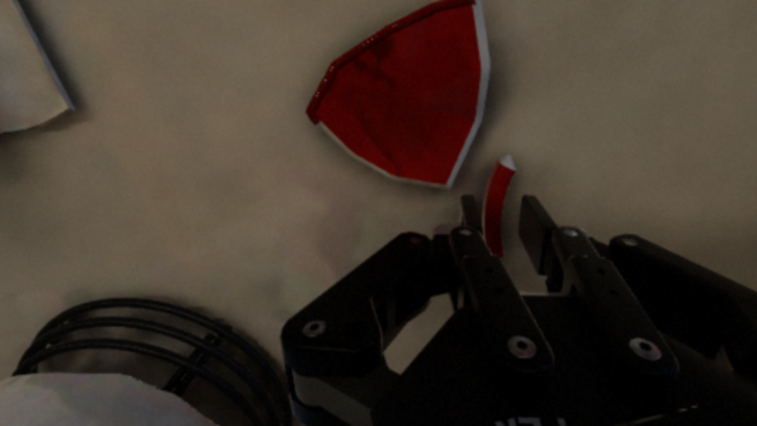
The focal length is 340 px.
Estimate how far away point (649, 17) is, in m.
0.15
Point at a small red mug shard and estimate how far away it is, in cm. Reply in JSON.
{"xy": [494, 230], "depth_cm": 17.2}
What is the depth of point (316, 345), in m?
0.07
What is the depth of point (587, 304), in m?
0.09
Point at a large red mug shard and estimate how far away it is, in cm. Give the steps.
Location: (428, 111)
Opposite edges: (355, 45), (483, 109)
Size in the image = √((483 − 355)² + (109 − 45)²) = 143 px
Real size ≈ 6.2 cm
Depth = focal length × real size / size in the image = 340 × 6.2 / 143 = 14.7 cm
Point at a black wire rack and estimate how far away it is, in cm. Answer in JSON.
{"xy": [58, 334], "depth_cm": 19.1}
